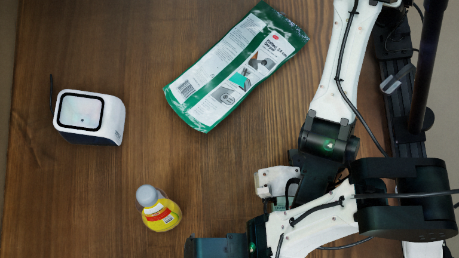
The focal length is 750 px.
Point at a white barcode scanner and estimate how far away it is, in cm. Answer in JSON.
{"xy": [72, 109], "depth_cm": 143.4}
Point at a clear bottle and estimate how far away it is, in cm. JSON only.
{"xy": [156, 219], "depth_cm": 129.3}
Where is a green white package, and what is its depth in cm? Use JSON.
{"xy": [226, 70], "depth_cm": 147.2}
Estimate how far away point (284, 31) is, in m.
1.48
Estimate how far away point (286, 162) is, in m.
1.39
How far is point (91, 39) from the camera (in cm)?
155.9
